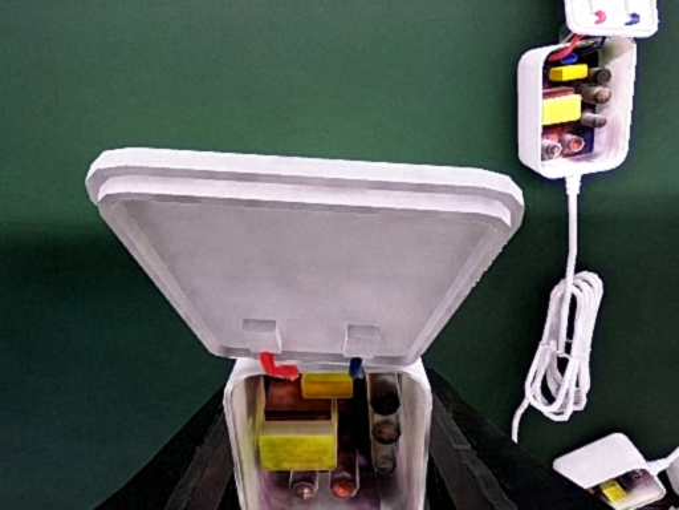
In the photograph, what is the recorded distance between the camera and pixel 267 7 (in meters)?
0.17

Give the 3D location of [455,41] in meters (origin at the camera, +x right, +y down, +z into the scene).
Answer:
(0.047, -0.086, 0.177)

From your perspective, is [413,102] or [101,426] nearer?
[413,102]

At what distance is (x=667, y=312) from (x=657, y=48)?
134mm

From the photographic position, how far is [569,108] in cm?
16.8

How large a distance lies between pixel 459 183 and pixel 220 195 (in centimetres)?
1.6

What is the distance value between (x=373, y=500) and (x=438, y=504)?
0.02 metres

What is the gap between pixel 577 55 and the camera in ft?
0.57

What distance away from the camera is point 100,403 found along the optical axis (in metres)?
0.25

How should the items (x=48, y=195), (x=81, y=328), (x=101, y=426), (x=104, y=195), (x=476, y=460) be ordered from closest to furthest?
(x=104, y=195)
(x=476, y=460)
(x=48, y=195)
(x=81, y=328)
(x=101, y=426)

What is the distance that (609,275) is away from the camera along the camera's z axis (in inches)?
8.78

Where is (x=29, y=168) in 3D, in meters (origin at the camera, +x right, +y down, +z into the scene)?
(-0.139, -0.039, 0.197)

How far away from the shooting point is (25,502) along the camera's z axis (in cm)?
28.9

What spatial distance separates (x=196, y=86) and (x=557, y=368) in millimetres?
235

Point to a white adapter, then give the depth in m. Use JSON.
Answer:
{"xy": [403, 254], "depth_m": 0.037}

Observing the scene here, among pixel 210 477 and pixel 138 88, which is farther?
pixel 138 88

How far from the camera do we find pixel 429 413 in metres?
0.07

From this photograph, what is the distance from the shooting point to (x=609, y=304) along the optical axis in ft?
0.76
